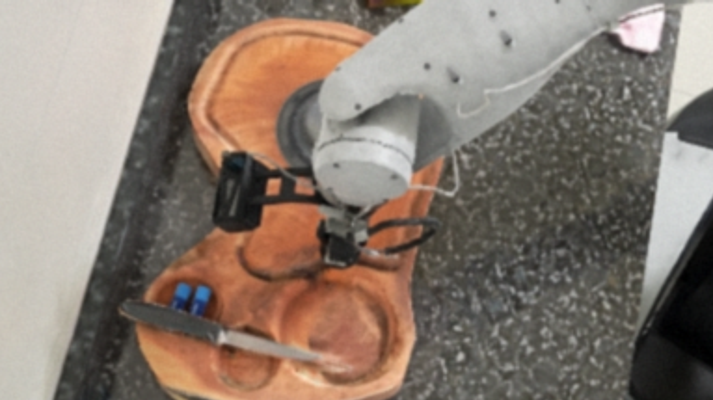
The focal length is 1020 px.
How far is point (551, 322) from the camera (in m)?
1.185
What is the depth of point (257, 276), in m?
1.083
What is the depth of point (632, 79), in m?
1.296
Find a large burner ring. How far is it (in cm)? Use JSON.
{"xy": [298, 97], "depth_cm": 114.0}
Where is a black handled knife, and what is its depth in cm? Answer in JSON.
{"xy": [196, 328], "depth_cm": 104.2}
